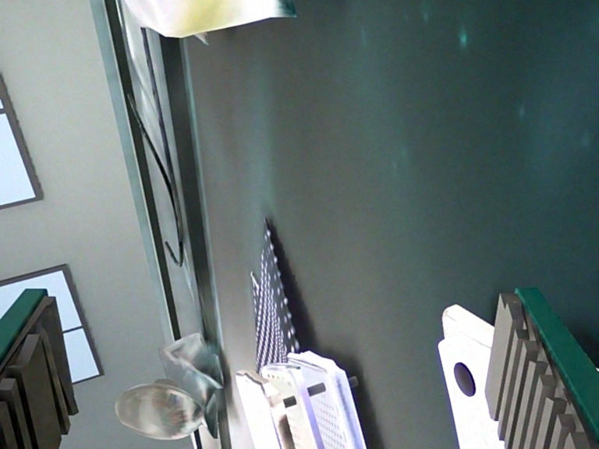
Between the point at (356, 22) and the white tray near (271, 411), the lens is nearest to the point at (356, 22).
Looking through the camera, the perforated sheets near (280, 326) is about 55 centimetres away.
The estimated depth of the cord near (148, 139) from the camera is 108 centimetres.
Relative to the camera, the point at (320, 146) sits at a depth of 39 centimetres.
